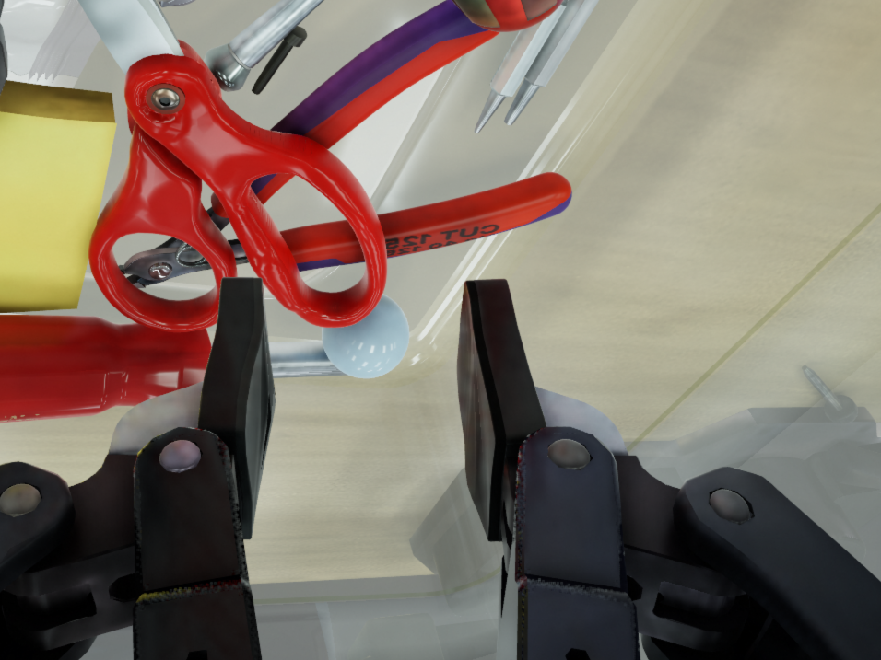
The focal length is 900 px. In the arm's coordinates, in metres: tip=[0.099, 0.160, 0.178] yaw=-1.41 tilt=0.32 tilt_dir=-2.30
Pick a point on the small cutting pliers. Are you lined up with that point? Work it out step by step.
Small cutting pliers: pixel (445, 28)
Where the gripper would land: (284, 63)
Offset right in the picture ≈ 0.033 m
Offset up in the picture ≈ 0.013 m
Picture right, in the arm's axes = (cos(yaw), sin(yaw)) = (cos(-1.41), sin(-1.41)) = (0.160, -0.987)
Picture up, in the arm's axes = (-sin(yaw), cos(yaw)) = (0.987, 0.160)
Move = offset right · picture right + offset up · picture up = 0.033 · (0.160, -0.987) + 0.013 · (0.987, 0.160) = (0.018, -0.030) m
Goal = tip + move = (0.099, 0.160) + (0.018, -0.030) = (0.117, 0.130) m
Distance to move = √(0.018² + (-0.030)²) = 0.035 m
Lined up (within 0.02 m)? 0.035 ≥ 0.02, so no
